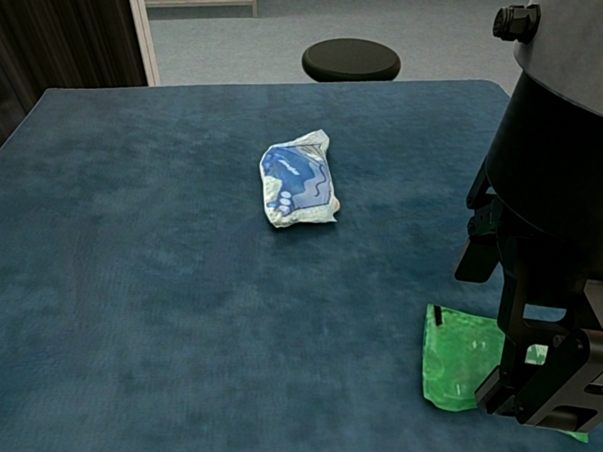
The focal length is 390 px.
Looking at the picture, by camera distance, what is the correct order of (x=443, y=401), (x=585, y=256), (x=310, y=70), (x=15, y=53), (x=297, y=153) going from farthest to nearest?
(x=310, y=70) → (x=15, y=53) → (x=297, y=153) → (x=443, y=401) → (x=585, y=256)

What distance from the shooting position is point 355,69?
3.979 feet

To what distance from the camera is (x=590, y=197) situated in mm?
123

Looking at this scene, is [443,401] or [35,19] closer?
[443,401]

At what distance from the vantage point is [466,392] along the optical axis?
0.746 ft

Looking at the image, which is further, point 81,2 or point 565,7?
point 81,2

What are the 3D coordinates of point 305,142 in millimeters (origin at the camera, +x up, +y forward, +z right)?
(84, 397, 4)

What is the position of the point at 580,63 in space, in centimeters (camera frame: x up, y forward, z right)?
(4.3, 10.4, 7.4)

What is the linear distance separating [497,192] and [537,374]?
0.237 feet

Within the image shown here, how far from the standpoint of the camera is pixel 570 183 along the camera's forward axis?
0.125 metres

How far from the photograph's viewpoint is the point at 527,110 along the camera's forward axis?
0.433ft

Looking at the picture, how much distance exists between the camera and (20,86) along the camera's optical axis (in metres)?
0.596

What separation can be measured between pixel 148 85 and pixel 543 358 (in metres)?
0.800

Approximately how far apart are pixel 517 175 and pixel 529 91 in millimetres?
29

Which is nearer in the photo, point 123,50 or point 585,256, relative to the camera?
point 585,256

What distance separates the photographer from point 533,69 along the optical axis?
118 mm

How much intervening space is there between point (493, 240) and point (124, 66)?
72.6 centimetres

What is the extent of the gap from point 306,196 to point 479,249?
15.1cm

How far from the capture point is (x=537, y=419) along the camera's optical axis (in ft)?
0.506

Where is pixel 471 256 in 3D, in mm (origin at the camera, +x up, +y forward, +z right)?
(-20, 253, 109)

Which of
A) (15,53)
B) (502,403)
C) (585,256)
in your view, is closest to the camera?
(585,256)

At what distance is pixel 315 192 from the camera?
0.349 m

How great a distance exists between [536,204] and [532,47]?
0.052 metres
